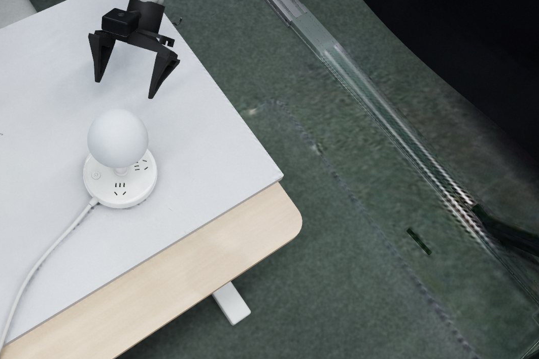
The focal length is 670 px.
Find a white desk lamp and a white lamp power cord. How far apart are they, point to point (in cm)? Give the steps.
White desk lamp: pixel (128, 159), depth ≈ 95.7 cm
White lamp power cord: pixel (65, 234), depth ≈ 106.1 cm
Gap across the image ≈ 16.9 cm
Depth gap = 106.1 - 95.7 = 10.4 cm
Straight-line distance = √(gap across the image² + depth gap²) = √(16.9² + 10.4²) = 19.8 cm
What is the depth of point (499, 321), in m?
1.801
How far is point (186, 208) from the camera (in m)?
1.119
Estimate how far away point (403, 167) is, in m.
1.943
